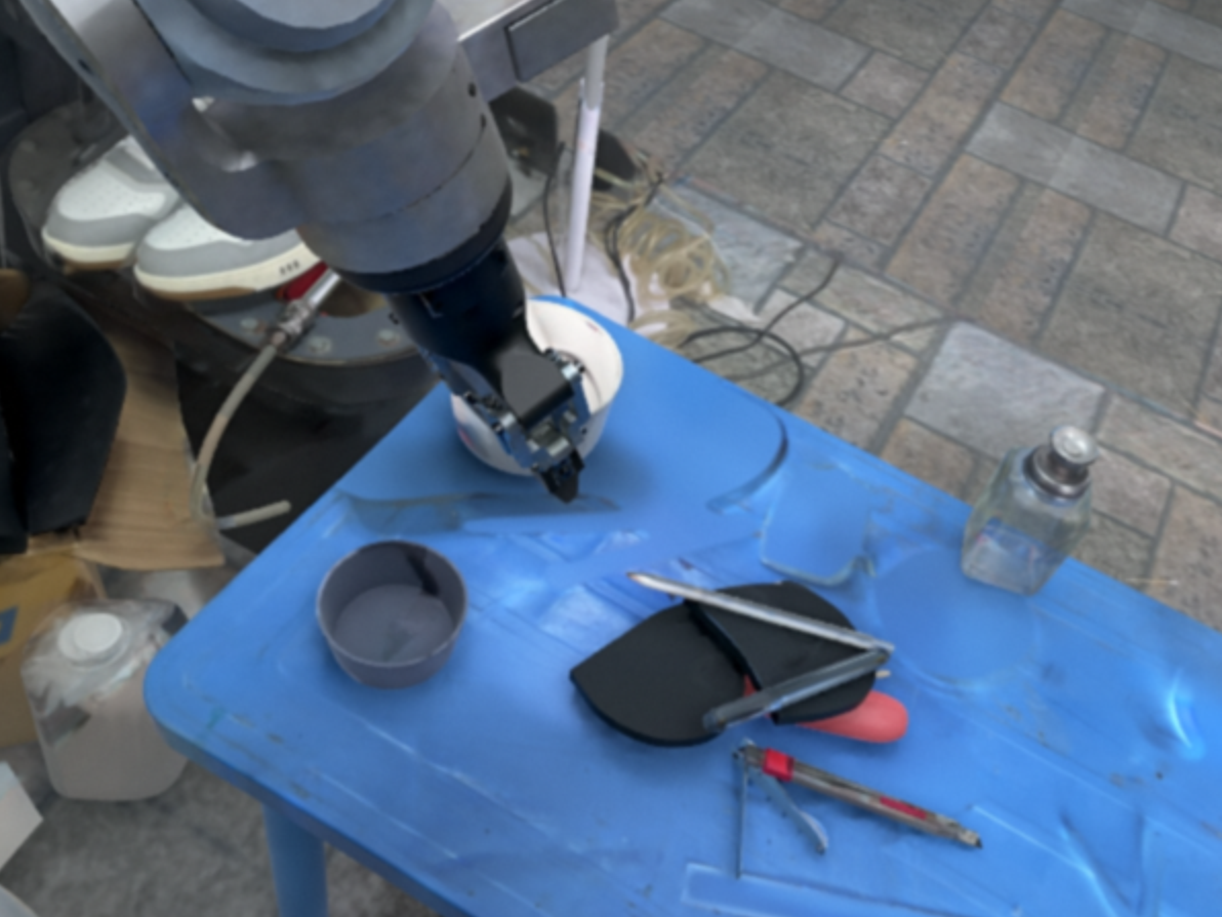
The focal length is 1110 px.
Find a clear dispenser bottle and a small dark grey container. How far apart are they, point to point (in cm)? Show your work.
Clear dispenser bottle: pixel (1028, 536), depth ~ 67.1 cm
Small dark grey container: pixel (419, 616), depth ~ 63.5 cm
Offset in the image plane ~ 36.2 cm
Depth offset = 67.1 - 63.5 = 3.6 cm
Total distance = sqrt(offset in the image plane**2 + depth offset**2) = sqrt(36.2**2 + 3.6**2) = 36.4 cm
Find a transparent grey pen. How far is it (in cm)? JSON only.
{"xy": [835, 671], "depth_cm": 60.8}
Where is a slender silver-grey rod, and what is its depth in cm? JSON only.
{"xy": [698, 593], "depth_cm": 63.8}
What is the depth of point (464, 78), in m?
0.328
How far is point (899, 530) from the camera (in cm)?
73.6
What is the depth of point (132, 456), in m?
0.919
